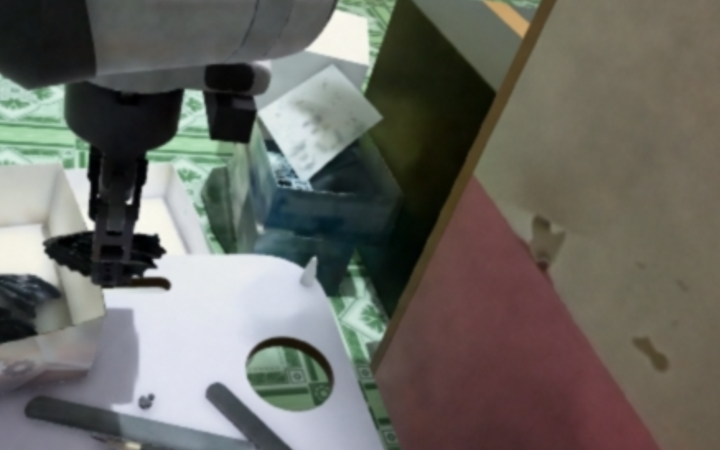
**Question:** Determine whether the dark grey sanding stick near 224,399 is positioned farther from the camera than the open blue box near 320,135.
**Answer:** no

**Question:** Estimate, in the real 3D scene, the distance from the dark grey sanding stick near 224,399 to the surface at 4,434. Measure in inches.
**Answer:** 6.6 in

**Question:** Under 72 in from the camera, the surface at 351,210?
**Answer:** yes

